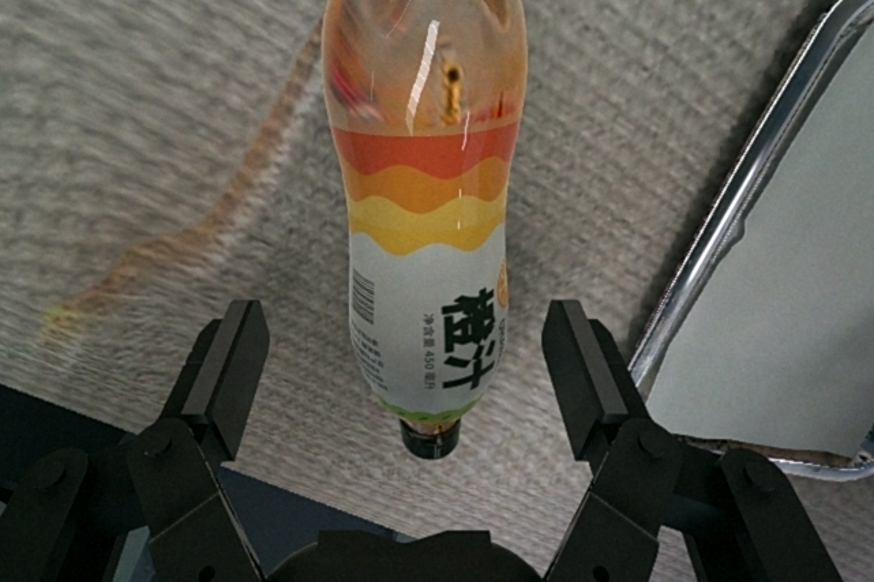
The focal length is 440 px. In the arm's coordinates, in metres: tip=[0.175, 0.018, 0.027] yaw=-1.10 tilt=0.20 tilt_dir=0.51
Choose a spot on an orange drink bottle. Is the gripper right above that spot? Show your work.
Orange drink bottle: pixel (404, 158)
Where the gripper would land: (406, 278)
Gap right in the picture: about -0.001 m
Gap up in the picture: about 0.043 m
Picture right, in the arm's axes = (cos(yaw), sin(yaw)) = (cos(-1.10), sin(-1.10)) = (0.454, -0.891)
Picture up, in the arm's axes = (-sin(yaw), cos(yaw)) = (0.891, 0.454)
Move = gap right * picture right + gap up * picture up = -0.001 * (0.454, -0.891) + 0.043 * (0.891, 0.454) = (0.038, 0.020) m
Target = tip + move = (0.175, 0.018) + (0.038, 0.020) = (0.213, 0.038) m
Length of the move = sqrt(0.038^2 + 0.020^2) = 0.043 m
Lined up (within 0.02 m)? 0.043 >= 0.02, so no
